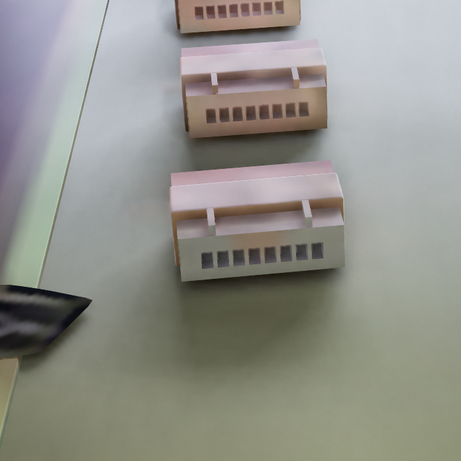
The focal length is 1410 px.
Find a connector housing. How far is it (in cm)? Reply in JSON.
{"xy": [275, 81], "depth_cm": 29.7}
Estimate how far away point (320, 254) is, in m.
0.252
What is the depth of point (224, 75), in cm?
29.7
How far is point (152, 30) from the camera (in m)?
0.350
